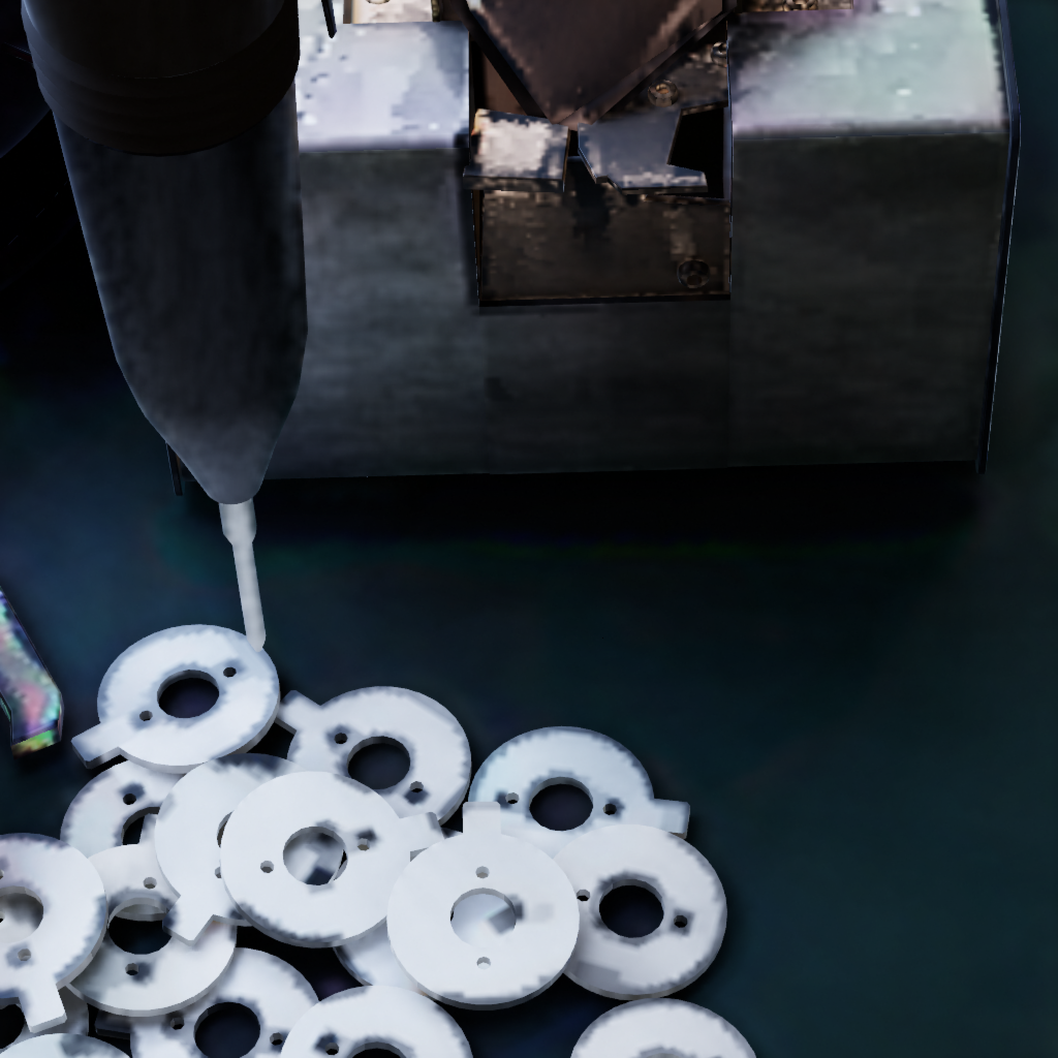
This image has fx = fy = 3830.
Q: How wide do my fingers need to spread to hold the washer at (450, 957) in inches? Tell me briefly.
A: About 1.1 inches, judging by the image.
Q: Looking at this photo, what's the depth of the washer at (450, 957) in inches? Answer in a sentence.
A: The camera is 21.3 inches from the washer at (450, 957).
